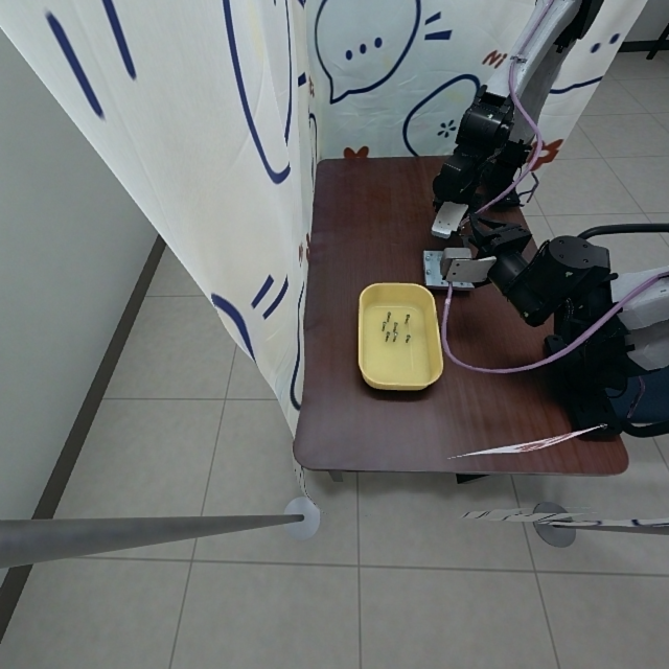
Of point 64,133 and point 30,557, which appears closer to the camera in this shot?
point 30,557

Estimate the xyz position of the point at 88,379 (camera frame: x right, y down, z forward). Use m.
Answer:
(-1.102, 0.204, 1.367)

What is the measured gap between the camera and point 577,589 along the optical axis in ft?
3.326

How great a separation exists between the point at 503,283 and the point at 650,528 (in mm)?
785

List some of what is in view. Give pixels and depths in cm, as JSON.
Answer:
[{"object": "yellow plastic storage box", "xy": [417, 370], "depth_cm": 63.7}]

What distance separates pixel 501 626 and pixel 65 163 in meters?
2.341

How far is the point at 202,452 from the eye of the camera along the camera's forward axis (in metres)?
1.290

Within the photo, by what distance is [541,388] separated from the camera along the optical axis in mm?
609

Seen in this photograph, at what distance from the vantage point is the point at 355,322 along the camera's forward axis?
2.319ft

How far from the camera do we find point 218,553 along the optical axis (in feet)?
3.634

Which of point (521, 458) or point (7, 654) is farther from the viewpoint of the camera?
point (7, 654)

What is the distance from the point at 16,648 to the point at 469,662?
1.462 m

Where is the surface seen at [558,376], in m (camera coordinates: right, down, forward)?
(0.436, 0.082, 0.593)

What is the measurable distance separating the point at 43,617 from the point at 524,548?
1673 mm

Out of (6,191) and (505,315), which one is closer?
(505,315)

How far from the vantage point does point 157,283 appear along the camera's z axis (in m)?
1.779

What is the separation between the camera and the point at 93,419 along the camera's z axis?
1379 millimetres

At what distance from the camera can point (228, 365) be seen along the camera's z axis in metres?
1.491
